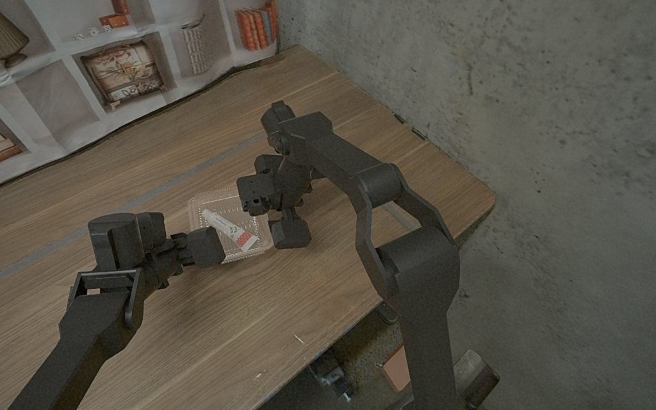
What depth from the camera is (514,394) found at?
3.844ft

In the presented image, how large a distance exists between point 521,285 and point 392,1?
2.398 ft

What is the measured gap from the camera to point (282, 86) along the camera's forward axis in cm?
100.6

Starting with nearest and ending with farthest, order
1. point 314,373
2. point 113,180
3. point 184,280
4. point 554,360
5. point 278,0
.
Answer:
point 184,280 < point 113,180 < point 554,360 < point 278,0 < point 314,373

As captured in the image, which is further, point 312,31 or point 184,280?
point 312,31

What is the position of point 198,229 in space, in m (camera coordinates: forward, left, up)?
(0.589, 0.207, -0.039)

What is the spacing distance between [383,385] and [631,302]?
36.35 inches

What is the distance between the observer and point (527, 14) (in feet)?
1.963

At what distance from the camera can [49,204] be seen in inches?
29.68

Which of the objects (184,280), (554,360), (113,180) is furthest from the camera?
(554,360)

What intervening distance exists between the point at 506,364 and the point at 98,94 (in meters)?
1.310

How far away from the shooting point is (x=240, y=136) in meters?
0.891

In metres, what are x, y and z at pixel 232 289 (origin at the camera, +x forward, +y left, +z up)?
(0.672, 0.175, -0.155)

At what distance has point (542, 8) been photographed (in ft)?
1.894

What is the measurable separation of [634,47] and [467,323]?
0.898m

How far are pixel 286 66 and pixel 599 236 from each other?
33.83 inches

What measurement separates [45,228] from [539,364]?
122.7cm

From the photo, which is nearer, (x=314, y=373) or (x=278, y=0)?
(x=278, y=0)

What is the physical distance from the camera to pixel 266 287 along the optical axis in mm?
678

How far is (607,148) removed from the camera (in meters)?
0.603

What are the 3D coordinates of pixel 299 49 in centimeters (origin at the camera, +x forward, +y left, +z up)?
(111.2, 8.6, 47.1)

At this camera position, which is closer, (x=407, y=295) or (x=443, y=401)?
(x=407, y=295)

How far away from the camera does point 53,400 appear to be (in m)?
0.321
